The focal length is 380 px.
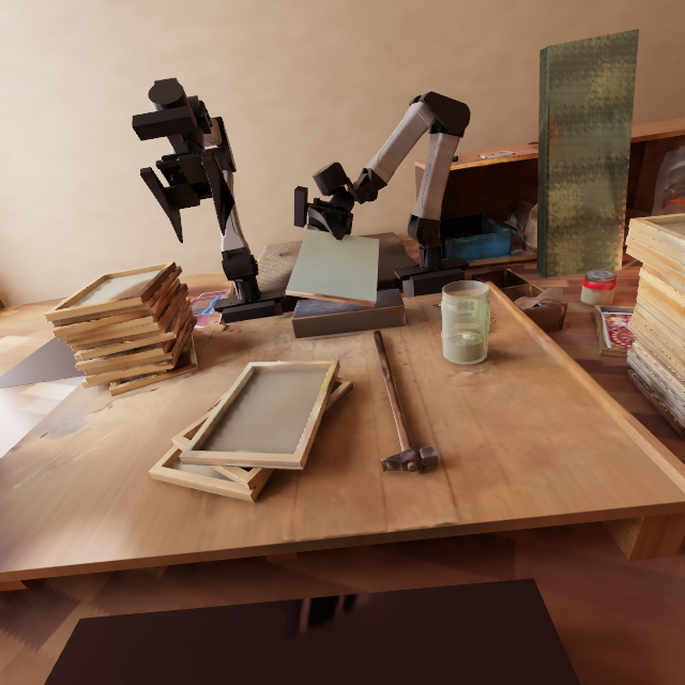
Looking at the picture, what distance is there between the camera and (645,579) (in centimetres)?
40.7

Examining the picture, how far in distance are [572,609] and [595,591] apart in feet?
0.12

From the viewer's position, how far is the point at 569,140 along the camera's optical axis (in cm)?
104.4

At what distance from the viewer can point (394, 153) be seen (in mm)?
891

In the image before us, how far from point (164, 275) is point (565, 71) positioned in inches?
45.09

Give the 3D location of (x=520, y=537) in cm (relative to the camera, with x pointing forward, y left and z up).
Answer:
(46.6, -22.1, -24.2)

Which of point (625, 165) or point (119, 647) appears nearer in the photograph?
point (119, 647)

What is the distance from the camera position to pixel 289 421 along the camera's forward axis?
0.52 meters

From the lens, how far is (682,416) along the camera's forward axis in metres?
0.55

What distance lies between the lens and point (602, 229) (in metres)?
1.10

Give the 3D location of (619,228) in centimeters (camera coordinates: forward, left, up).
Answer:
(109.1, -80.3, 33.1)

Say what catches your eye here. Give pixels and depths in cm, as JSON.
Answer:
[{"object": "long dark brown rod", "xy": [406, 459], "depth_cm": 43.7}]

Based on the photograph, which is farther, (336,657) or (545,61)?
(545,61)

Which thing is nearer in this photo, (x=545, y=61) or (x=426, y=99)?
(x=426, y=99)

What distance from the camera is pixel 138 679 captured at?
1.052 feet

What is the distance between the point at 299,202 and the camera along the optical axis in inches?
34.89

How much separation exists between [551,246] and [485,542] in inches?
37.76

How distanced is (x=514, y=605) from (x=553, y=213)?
1.09 metres
